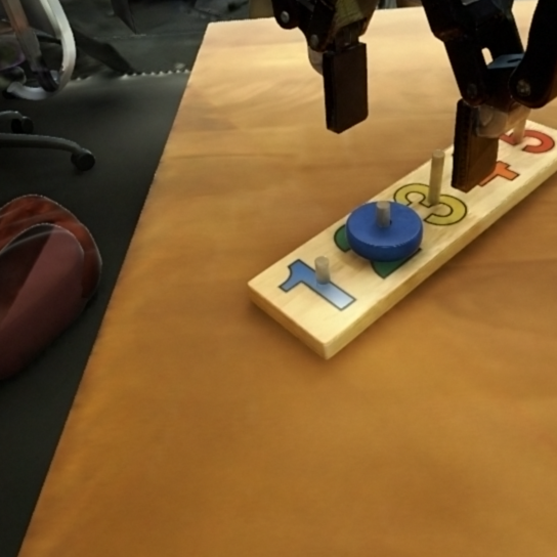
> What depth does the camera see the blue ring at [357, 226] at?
Approximately 287 mm.
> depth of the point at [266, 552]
Approximately 209 mm.
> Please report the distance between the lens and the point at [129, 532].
Approximately 220 mm.
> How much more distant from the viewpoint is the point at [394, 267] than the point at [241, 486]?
Approximately 52 mm.
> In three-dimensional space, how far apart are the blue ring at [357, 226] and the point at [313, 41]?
Approximately 93 mm.
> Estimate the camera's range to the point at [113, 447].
Approximately 244 mm.
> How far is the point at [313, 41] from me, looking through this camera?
Approximately 234 mm.
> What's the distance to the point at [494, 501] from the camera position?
Approximately 211 mm.
